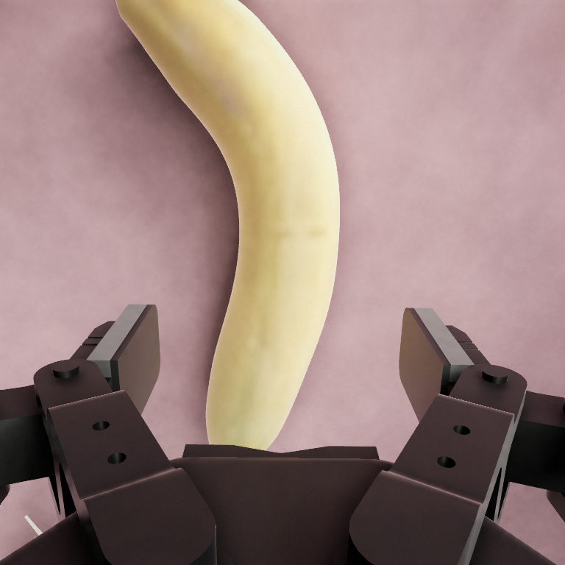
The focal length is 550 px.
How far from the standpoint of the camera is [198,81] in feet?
0.562

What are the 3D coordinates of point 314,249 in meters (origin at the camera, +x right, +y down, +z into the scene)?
(0.011, -0.012, 0.190)

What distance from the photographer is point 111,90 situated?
0.670 feet

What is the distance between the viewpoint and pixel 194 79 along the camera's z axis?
0.171 m

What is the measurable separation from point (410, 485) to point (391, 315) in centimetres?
17.2

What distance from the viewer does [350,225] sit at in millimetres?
223

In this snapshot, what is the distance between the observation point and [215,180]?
21.6 cm

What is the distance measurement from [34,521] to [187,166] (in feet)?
0.625

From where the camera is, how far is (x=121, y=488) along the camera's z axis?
0.216 ft

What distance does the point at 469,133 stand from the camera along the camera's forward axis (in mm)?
212

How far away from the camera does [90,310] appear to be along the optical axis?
23.3 centimetres

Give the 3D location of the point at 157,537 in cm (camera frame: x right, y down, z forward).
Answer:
(-1.3, 2.7, 5.8)

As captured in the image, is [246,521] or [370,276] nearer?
[246,521]

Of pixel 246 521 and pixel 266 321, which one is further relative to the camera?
pixel 266 321

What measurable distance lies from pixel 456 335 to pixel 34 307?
17.5 cm

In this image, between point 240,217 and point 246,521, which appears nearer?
point 246,521

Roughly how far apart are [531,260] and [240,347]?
126 mm
